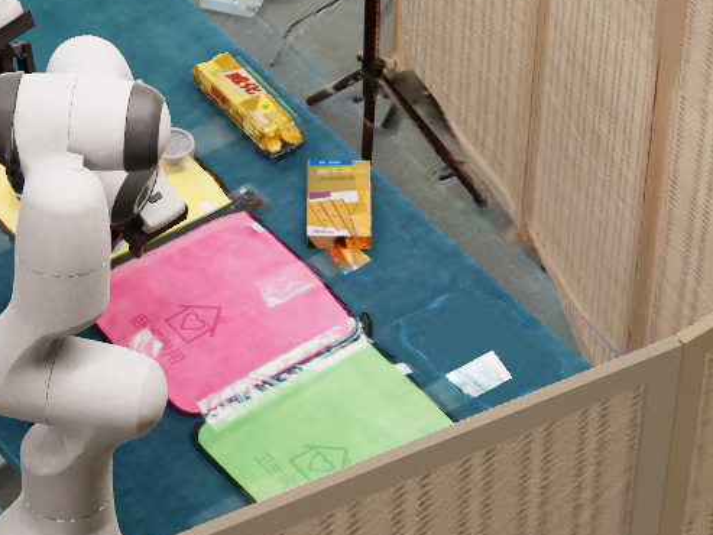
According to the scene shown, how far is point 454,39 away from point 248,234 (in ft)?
3.746

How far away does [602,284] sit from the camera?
17.328 ft

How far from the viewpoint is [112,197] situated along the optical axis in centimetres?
424.4

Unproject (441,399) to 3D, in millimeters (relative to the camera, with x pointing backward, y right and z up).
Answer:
(-4489, 113, -175)

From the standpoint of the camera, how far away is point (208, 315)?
4584 millimetres

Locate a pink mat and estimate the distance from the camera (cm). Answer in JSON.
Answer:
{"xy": [224, 269], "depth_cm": 464.6}

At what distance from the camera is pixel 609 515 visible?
336.9 centimetres

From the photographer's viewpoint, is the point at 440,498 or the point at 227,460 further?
the point at 227,460

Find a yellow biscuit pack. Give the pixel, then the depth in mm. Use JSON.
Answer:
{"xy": [271, 114], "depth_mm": 4810}

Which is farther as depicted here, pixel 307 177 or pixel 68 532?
pixel 307 177

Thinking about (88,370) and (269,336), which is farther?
(269,336)

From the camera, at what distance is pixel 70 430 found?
13.119 ft

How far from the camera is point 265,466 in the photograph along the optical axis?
4.397 metres

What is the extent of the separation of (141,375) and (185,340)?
1.915 feet

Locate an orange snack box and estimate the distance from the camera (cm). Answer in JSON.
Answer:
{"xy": [344, 195], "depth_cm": 471.8}

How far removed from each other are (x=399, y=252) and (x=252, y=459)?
43.2 centimetres

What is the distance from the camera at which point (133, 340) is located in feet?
14.923

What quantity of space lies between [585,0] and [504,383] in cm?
82.1

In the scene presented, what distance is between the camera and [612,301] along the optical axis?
524.1 centimetres

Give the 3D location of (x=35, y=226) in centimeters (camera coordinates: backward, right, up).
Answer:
(-384.0, -36.4, 4.7)
